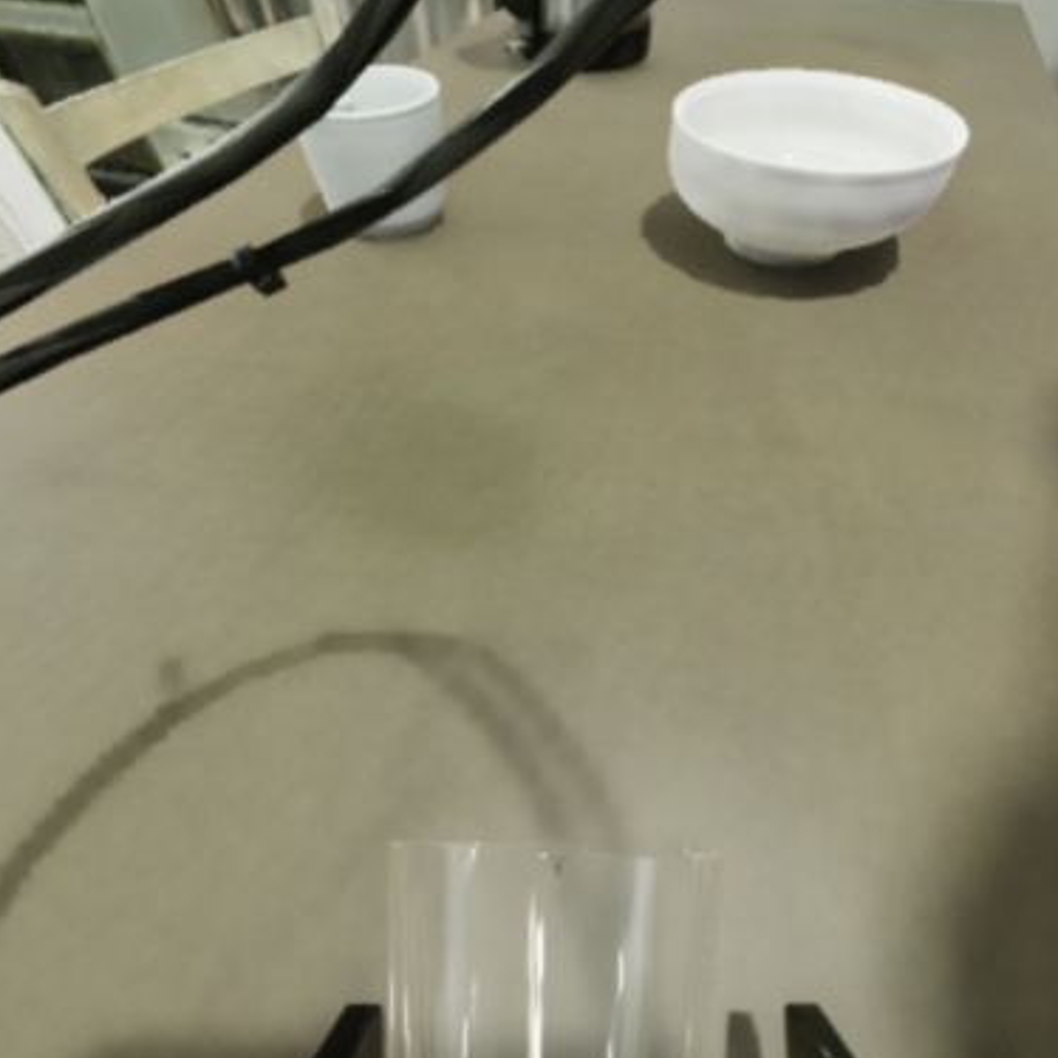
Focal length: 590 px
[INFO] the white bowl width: 147 millimeters
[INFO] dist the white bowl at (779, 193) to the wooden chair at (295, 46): 739 millimeters
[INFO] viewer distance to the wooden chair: 716 millimeters
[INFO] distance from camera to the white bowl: 303 millimeters
